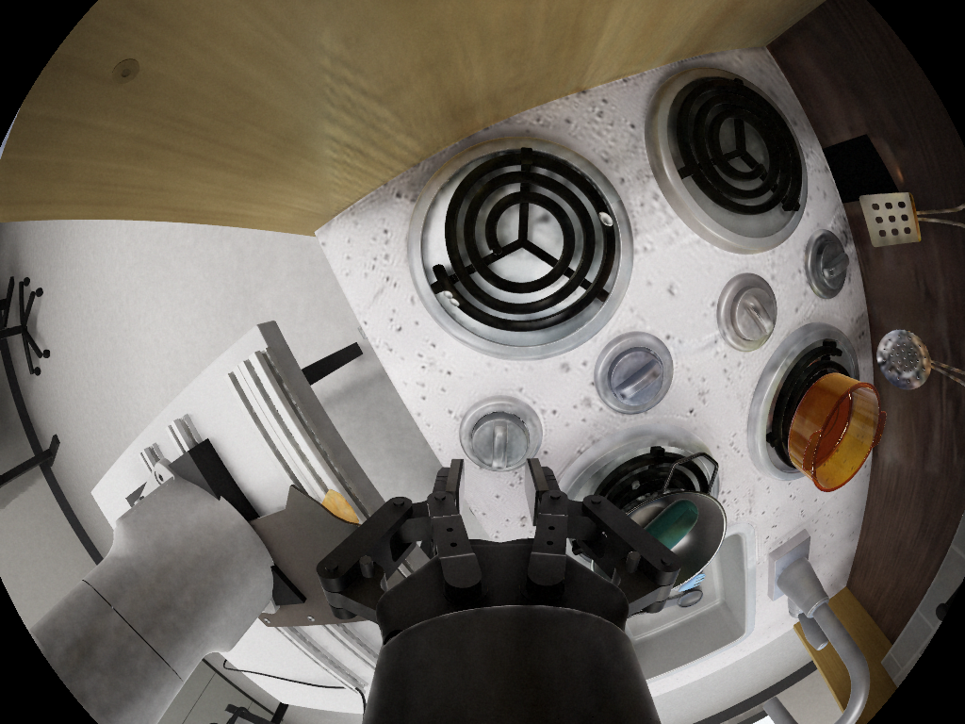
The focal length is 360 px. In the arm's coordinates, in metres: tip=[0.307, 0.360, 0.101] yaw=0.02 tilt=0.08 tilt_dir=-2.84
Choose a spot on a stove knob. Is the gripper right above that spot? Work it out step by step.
Stove knob: at (507, 435)
Spot straight below the gripper: (496, 460)
Offset right in the picture: about 0.006 m
Offset up in the picture: about 0.015 m
Picture right, in the arm's axes = (cos(yaw), sin(yaw)) = (cos(0.02), sin(0.02)) = (1.000, 0.020)
Picture up, in the arm's axes = (-sin(yaw), cos(yaw)) = (-0.020, 1.000)
Move = offset right * picture right + offset up * picture up = 0.006 * (1.000, 0.020) + 0.015 * (-0.020, 1.000) = (0.006, 0.015) m
Target = tip + move = (0.307, 0.360) + (0.006, 0.015) = (0.313, 0.375) m
Distance to move = sqrt(0.006^2 + 0.015^2) = 0.016 m
Lined up (within 0.02 m)? 0.016 < 0.02, so yes
